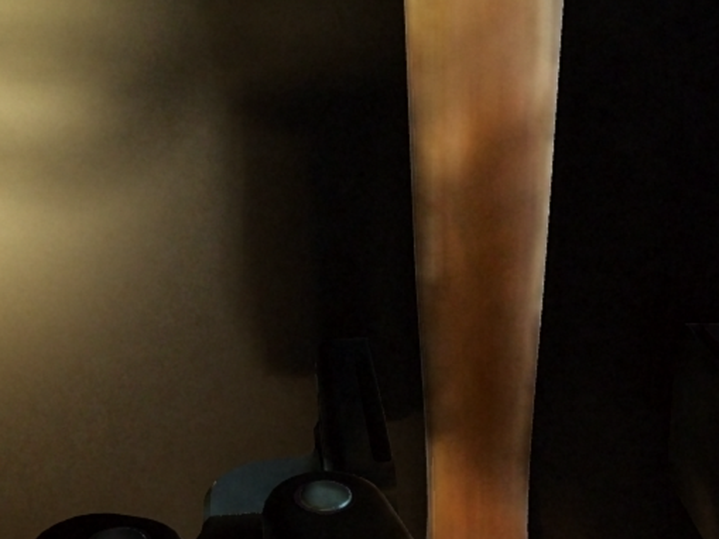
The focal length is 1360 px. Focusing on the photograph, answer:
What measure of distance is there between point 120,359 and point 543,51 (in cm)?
6.8

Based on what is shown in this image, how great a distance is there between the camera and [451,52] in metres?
0.16

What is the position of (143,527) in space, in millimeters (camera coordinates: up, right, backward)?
(-23, -19, -118)

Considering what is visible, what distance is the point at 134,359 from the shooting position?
17.9cm

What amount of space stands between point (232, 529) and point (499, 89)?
2.47 inches

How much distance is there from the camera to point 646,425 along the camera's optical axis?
0.614 feet

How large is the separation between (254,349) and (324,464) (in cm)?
4.3

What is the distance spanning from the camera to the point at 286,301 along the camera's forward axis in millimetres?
177

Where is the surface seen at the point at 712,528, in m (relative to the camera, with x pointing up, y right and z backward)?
(-0.030, 0.040, -0.158)

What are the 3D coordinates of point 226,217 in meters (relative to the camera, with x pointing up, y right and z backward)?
(0.007, -0.017, -0.173)

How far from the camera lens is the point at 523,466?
177 millimetres

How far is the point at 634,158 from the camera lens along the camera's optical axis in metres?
0.17

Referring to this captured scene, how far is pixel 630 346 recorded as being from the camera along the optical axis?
0.600 ft

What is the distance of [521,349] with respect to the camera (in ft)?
0.56

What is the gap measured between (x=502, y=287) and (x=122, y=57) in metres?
0.06

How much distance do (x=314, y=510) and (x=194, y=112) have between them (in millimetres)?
64

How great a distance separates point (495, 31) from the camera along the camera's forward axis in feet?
0.52

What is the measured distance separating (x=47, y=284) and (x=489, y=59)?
6.3 centimetres
